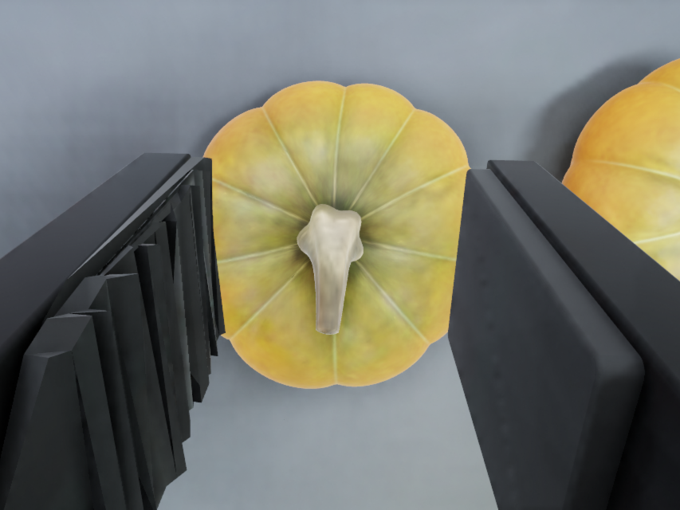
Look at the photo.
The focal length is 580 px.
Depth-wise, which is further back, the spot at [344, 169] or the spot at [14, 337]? The spot at [344, 169]
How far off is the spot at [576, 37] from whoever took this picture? 18.3 cm
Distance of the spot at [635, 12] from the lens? 18.3 cm
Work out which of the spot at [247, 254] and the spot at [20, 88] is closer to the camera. The spot at [247, 254]
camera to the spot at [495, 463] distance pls 6.1 cm
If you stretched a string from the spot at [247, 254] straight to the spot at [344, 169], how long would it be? 3.0 cm
